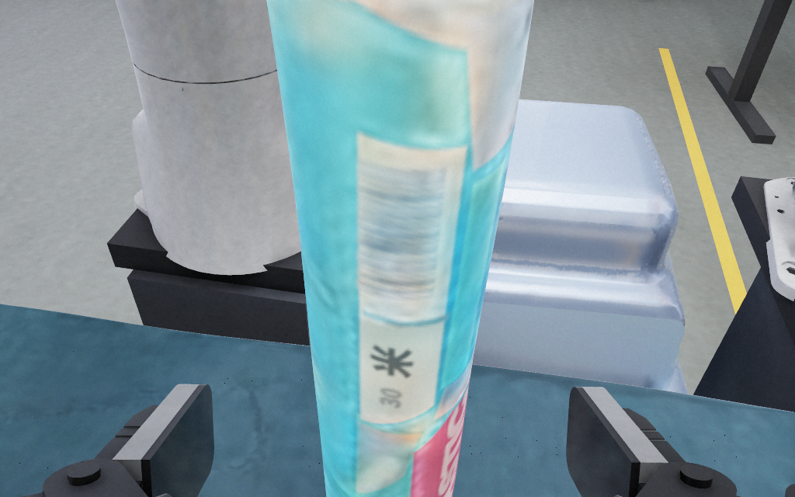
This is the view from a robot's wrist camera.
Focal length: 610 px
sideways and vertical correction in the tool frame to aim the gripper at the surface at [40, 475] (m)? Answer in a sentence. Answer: To line the gripper up with the surface at [40, 475] in its own frame, it should move 0.193 metres left and 0.116 metres down.
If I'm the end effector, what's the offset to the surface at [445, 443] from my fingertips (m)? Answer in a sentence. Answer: The TCP reaches the surface at [445, 443] after a tool-frame translation of 0.015 metres right, 0.016 metres down and 0.013 metres forward.
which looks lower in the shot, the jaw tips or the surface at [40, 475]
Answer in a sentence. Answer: The surface at [40, 475] is lower in the shot.
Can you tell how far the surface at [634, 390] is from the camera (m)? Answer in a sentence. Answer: The picture puts the surface at [634, 390] at a depth of 0.392 metres.
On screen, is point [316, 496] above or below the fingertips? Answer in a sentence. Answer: Point [316, 496] appears below the fingertips in the picture.
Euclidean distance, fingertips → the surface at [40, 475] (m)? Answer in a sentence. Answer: The straight-line distance between the gripper tips and the surface at [40, 475] is 0.281 metres.
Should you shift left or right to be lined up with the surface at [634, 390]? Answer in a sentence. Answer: The lateral correction needed for the surface at [634, 390] is to the right.
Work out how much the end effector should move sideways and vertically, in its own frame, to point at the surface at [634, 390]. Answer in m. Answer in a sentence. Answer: To line the gripper up with the surface at [634, 390] in its own frame, it should move 0.156 metres right and 0.092 metres down.
